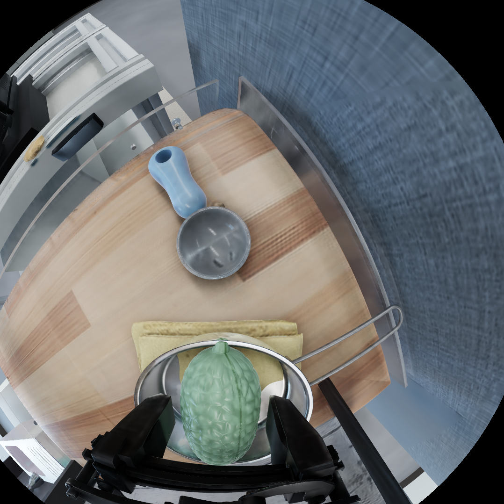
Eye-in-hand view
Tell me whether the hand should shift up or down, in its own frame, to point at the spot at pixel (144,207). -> up
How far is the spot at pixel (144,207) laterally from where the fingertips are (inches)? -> 1.9 in to the left
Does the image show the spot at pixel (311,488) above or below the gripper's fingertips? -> below
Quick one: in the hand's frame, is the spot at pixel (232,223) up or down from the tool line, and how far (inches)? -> 3.9 in up
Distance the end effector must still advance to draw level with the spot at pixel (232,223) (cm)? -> 2.0 cm
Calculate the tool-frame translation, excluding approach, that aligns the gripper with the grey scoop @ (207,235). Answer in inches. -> 0.3 in to the left and 3.7 in up
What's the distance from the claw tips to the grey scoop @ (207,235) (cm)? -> 9.8 cm
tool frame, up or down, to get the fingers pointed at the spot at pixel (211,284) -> up
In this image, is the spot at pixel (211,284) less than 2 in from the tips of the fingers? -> no
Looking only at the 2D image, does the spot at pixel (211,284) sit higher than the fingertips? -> yes
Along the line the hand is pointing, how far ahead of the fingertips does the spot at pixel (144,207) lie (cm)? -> 2.9 cm
